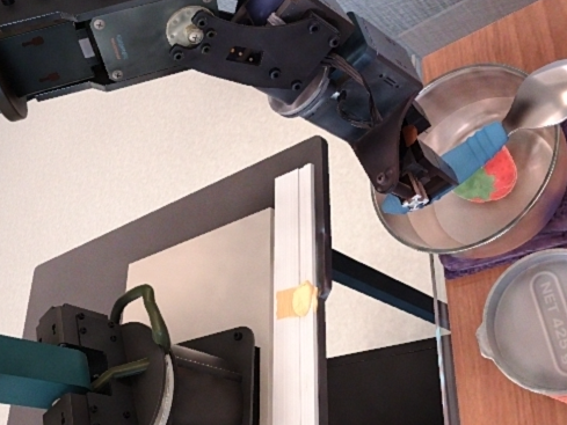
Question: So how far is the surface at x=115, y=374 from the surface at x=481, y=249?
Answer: Approx. 241 millimetres.

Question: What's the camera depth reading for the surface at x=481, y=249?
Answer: Approx. 357 millimetres.

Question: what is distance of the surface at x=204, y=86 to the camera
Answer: Approx. 2071 millimetres.

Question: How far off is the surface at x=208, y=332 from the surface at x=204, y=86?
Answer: Approx. 1610 millimetres.

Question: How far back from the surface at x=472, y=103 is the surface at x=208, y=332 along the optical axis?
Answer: Approx. 139 millimetres.

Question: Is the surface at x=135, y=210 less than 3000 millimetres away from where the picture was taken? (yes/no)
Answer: Yes.

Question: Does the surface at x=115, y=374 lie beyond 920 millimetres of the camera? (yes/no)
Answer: No.

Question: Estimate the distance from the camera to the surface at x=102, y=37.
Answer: Approx. 238 millimetres.

